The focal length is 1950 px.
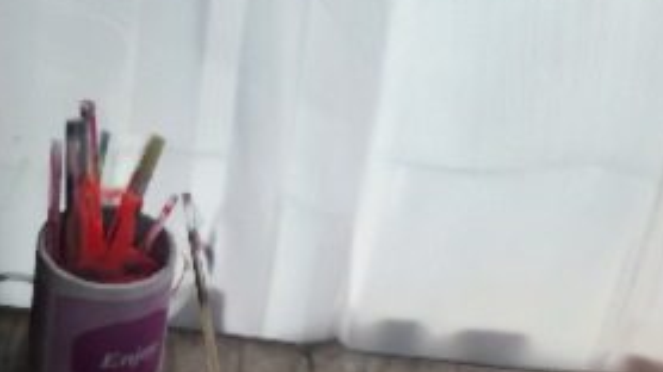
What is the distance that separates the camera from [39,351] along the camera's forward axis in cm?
115.2

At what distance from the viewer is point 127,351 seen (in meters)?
1.138

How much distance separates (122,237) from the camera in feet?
3.726

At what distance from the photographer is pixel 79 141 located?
3.677 ft

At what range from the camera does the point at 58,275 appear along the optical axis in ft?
3.642

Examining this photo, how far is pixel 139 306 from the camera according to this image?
1.121 m

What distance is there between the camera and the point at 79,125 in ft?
3.666

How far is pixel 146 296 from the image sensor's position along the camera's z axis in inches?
44.12

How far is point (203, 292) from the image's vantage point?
1.130 meters
